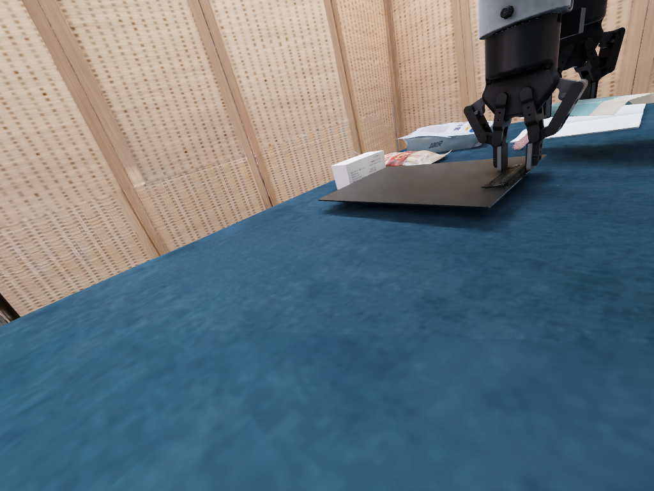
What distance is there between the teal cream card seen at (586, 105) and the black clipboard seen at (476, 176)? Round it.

about 8 in

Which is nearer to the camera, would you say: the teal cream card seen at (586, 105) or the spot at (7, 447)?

the spot at (7, 447)

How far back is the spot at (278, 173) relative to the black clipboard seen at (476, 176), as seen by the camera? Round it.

about 32 in

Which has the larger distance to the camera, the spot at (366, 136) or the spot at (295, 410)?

the spot at (366, 136)

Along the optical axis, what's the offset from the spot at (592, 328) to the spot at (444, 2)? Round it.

about 40 in

